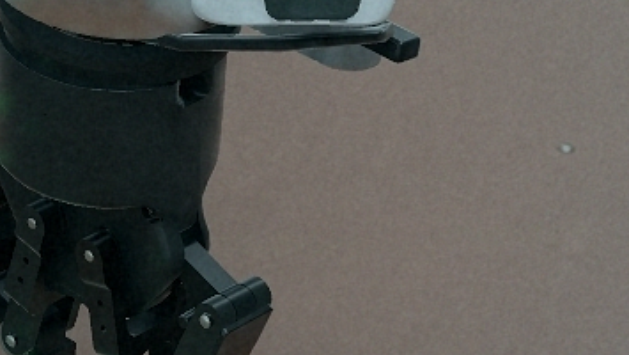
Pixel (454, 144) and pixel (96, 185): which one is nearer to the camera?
Pixel (96, 185)
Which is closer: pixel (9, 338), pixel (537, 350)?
Pixel (9, 338)
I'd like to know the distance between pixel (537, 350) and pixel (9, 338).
0.35 m
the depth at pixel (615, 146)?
2.05 m
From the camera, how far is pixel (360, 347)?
1.90 m
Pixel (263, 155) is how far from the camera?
2.02 m
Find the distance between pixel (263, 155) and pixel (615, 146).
0.15 m
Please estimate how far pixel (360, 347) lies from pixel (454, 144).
0.17 m
